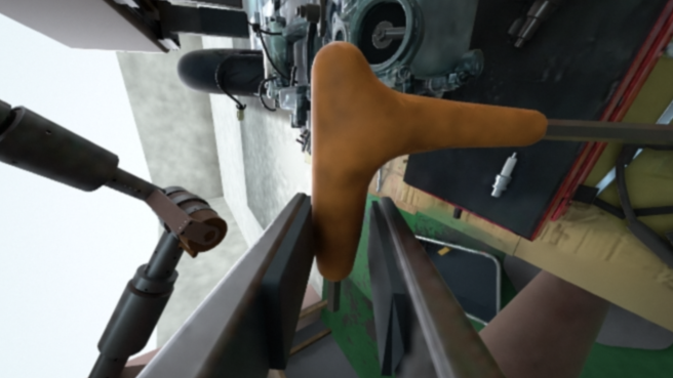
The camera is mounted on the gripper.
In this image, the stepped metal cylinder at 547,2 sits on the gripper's right.
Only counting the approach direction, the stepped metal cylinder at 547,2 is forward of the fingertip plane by 23 cm.
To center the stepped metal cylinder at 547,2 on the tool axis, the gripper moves 20 cm right and 14 cm up.
